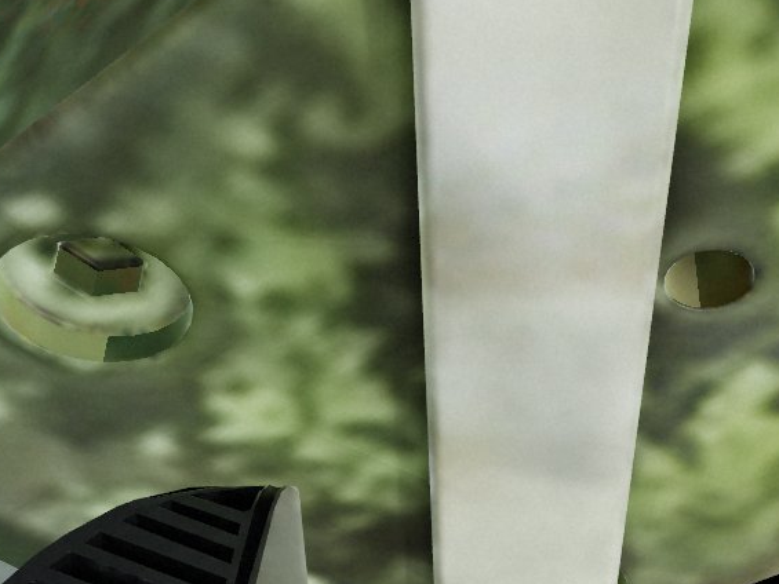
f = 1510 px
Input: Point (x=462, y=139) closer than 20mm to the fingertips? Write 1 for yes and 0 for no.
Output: 0
